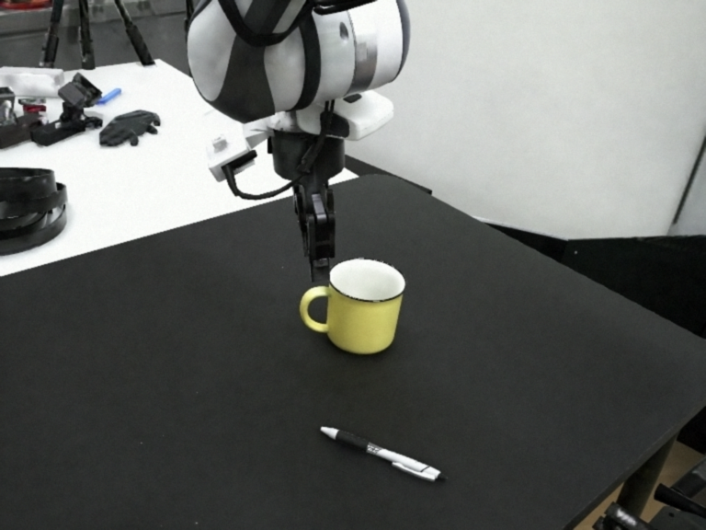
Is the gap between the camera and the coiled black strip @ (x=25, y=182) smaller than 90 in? Yep
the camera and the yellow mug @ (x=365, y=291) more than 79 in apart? Nope
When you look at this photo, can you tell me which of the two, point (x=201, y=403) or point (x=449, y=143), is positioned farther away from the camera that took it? The more distant is point (x=449, y=143).
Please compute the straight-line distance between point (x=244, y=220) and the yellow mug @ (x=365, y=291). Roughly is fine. I get 12 in.
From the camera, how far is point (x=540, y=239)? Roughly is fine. The depth is 64 in.
